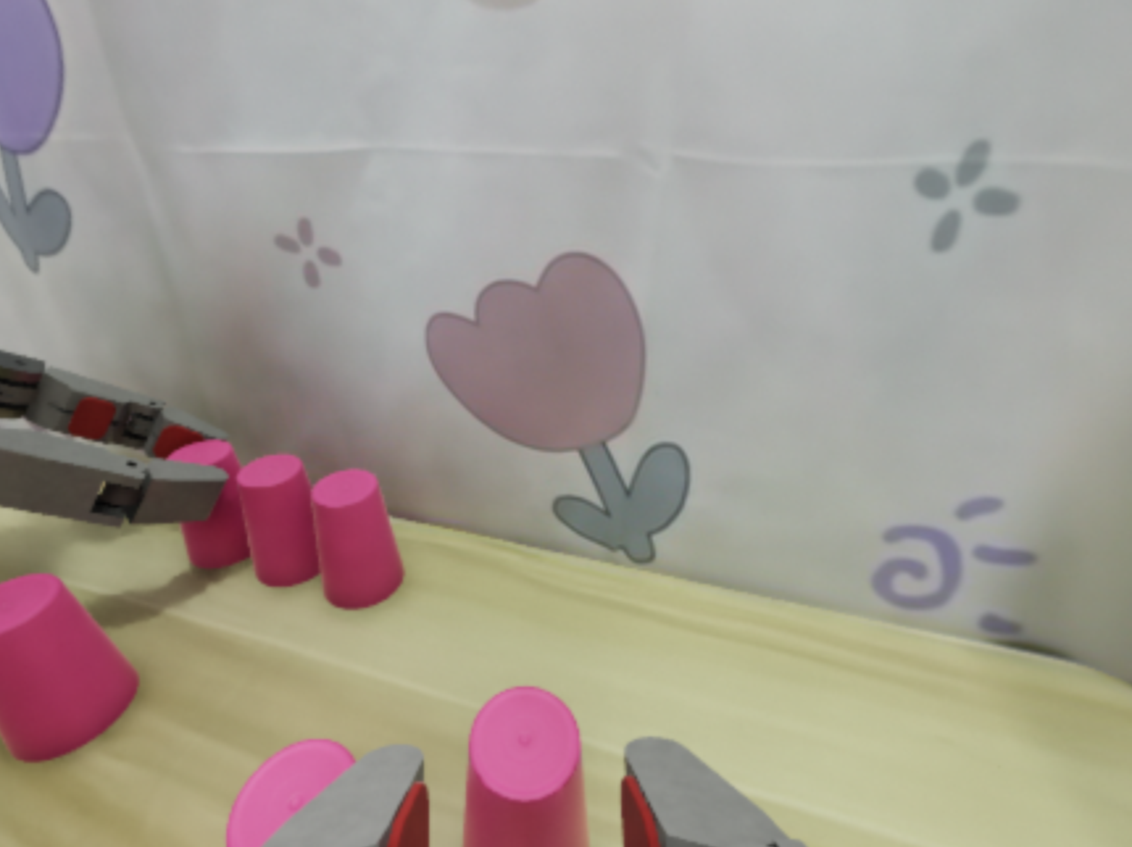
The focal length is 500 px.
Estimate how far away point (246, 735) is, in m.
0.276
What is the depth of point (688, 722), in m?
0.282
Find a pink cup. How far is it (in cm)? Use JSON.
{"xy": [533, 803], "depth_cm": 17.4}
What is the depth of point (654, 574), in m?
0.380
